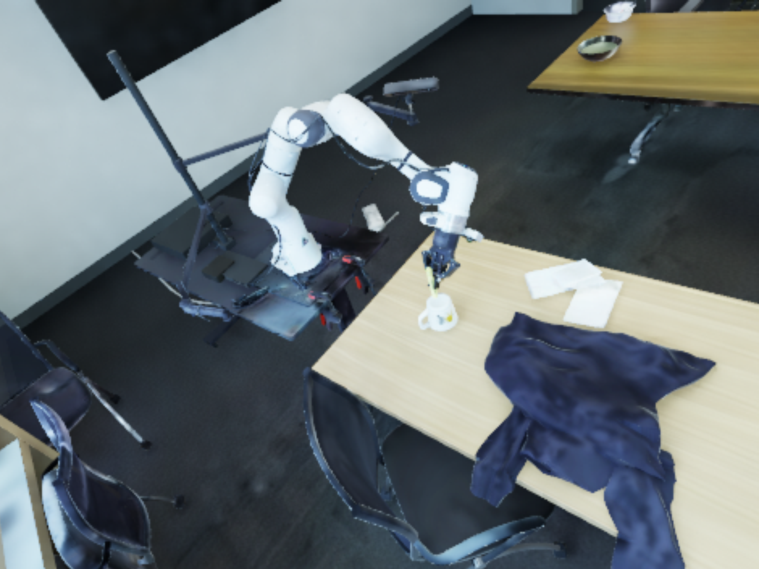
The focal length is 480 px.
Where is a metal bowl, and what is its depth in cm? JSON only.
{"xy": [588, 50], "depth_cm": 246.0}
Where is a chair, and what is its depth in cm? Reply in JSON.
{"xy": [89, 498], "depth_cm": 148.4}
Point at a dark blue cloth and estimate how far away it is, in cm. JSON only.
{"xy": [557, 417], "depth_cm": 118.0}
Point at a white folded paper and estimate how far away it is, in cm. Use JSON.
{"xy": [548, 286], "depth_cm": 153.1}
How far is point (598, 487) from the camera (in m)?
1.102
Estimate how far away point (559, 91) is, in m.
2.326
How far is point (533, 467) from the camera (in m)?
1.177
